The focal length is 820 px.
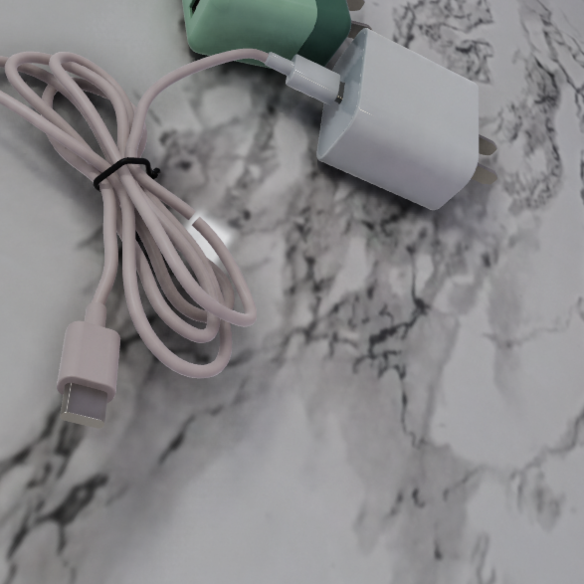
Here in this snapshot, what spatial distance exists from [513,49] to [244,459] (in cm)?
21.8

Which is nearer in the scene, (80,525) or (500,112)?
(80,525)

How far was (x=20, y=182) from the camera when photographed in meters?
0.200

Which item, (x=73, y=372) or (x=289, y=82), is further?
(x=289, y=82)

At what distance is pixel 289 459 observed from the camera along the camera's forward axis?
201 millimetres

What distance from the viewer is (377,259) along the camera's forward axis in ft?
0.798

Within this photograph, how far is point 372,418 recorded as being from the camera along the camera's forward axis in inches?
8.55

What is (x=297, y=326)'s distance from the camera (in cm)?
21.9

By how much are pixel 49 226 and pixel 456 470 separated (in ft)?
0.406

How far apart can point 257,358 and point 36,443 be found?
0.059 meters

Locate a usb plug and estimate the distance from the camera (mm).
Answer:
(297, 75), 238 mm

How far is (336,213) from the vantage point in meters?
0.244

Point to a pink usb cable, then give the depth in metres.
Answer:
(131, 152), 0.194 metres

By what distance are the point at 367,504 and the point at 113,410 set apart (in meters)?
0.067

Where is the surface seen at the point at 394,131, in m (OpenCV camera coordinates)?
(0.029, -0.046, 0.233)

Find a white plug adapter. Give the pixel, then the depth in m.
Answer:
(391, 108), 0.234 m

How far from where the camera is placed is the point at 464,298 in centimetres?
25.2

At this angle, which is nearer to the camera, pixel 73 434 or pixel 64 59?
pixel 73 434

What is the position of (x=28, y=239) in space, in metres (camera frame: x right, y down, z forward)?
(-0.063, -0.013, 0.195)

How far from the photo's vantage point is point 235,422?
0.198 meters
